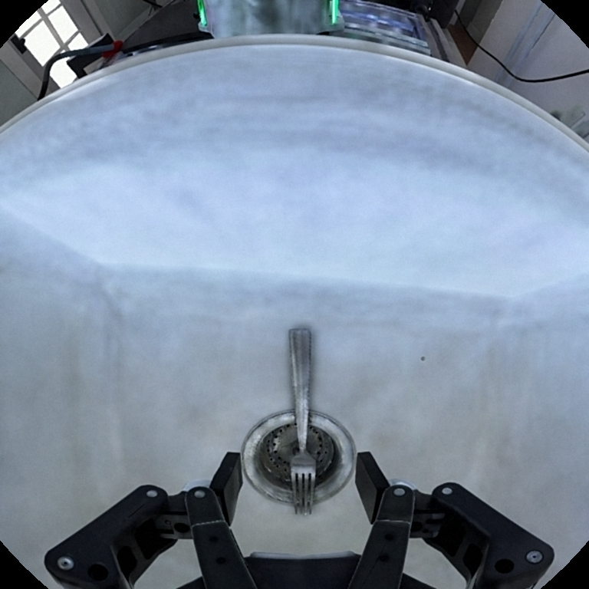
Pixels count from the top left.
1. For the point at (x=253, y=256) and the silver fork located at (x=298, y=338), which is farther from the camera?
the silver fork located at (x=298, y=338)
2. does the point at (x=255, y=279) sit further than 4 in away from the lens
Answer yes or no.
yes
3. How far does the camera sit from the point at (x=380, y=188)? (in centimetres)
8.9 cm
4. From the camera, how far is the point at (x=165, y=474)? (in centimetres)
22.3 cm
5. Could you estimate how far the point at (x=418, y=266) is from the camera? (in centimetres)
16.3 cm
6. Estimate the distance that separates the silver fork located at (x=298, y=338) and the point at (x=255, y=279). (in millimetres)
67 mm
